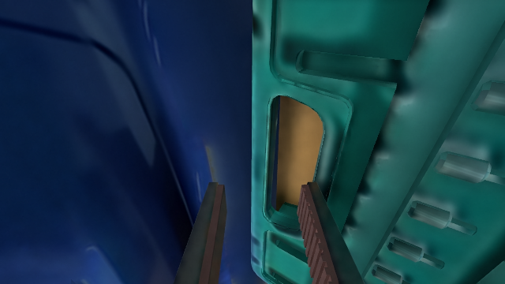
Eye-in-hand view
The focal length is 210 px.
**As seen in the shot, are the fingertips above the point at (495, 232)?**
Yes

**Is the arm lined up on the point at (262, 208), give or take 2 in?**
Yes

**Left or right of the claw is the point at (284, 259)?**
right

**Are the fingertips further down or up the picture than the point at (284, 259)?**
Up

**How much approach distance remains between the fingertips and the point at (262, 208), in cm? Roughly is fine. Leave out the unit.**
2

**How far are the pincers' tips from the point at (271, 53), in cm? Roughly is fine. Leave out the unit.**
7

